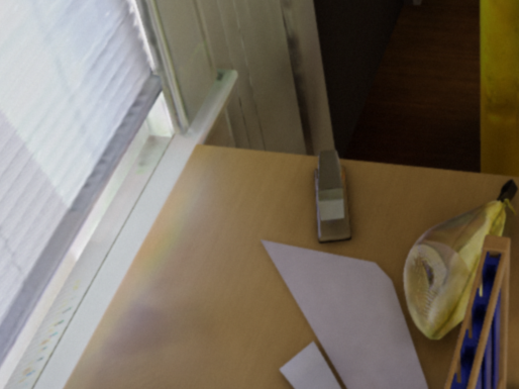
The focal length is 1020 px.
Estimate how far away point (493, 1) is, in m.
1.526
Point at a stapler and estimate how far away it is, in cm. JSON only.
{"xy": [331, 224], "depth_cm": 124.9}
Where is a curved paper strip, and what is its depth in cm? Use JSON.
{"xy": [314, 381], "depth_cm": 108.7}
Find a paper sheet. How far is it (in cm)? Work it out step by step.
Location: (367, 327)
Edge pixels: (327, 354), (401, 311)
Apparent span = √((401 - 327)² + (354 - 311)²) = 86 px
Real span ≈ 10.0 cm
Depth = focal length · real span / apparent span = 1020 · 10.0 / 86 = 118.6 cm
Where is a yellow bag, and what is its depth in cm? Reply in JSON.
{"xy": [453, 256], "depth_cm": 113.6}
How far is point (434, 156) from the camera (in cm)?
241.6
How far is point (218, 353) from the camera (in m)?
1.148
